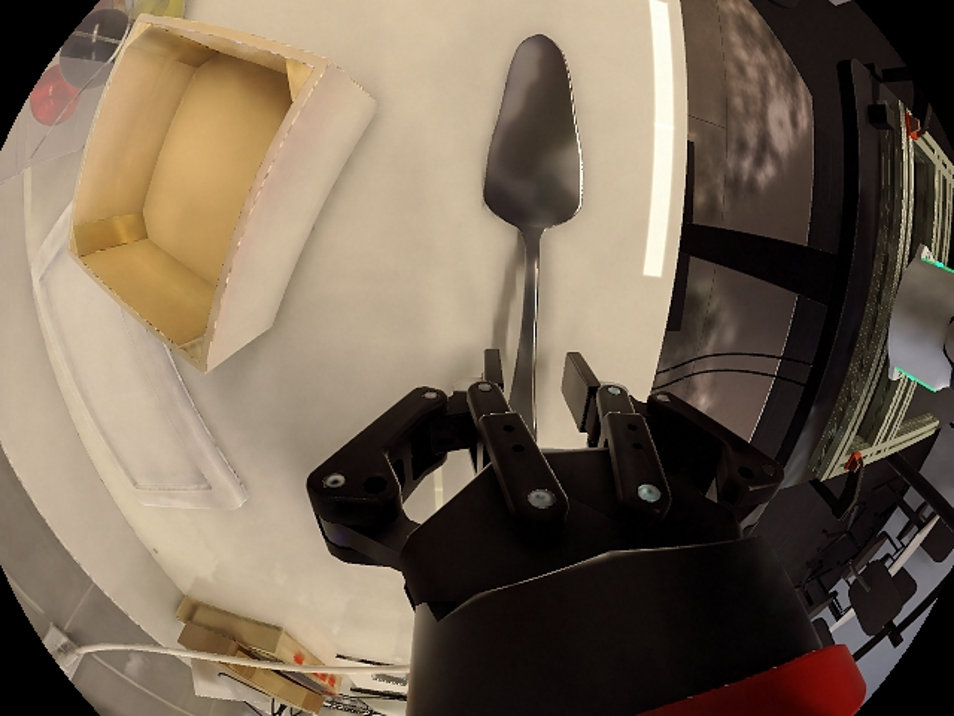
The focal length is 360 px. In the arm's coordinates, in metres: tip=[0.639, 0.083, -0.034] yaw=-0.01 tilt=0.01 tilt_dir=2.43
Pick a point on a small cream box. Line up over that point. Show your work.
Small cream box: pixel (261, 127)
Spot straight below the gripper: (526, 353)
Error right in the image ≈ -0.139 m
Error up in the image ≈ 0.122 m
Image right, in the arm's axes = (cos(yaw), sin(yaw)) = (cos(-0.01), sin(-0.01)) = (1.000, -0.010)
Image up, in the arm's axes = (-sin(yaw), cos(yaw)) = (0.010, 1.000)
Move = error right · image right + error up · image up = -0.139 · (1.000, -0.010) + 0.122 · (0.010, 1.000) = (-0.138, 0.123) m
Target = tip + move = (0.639, 0.083) + (-0.138, 0.123) = (0.501, 0.206) m
Distance to move = √((-0.138)² + 0.123²) = 0.185 m
Lined up already (within 0.02 m)? 0.185 ≥ 0.02, so no
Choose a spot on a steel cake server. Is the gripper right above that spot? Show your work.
Steel cake server: pixel (550, 169)
Spot straight below the gripper: (526, 353)
Error right in the image ≈ 0.005 m
Error up in the image ≈ 0.093 m
Image right, in the arm's axes = (cos(yaw), sin(yaw)) = (cos(-0.01), sin(-0.01)) = (1.000, -0.010)
Image up, in the arm's axes = (-sin(yaw), cos(yaw)) = (0.010, 1.000)
Move = error right · image right + error up · image up = 0.005 · (1.000, -0.010) + 0.093 · (0.010, 1.000) = (0.006, 0.093) m
Target = tip + move = (0.639, 0.083) + (0.006, 0.093) = (0.645, 0.176) m
Distance to move = √(0.006² + 0.093²) = 0.093 m
Lined up (within 0.02 m)? 0.093 ≥ 0.02, so no
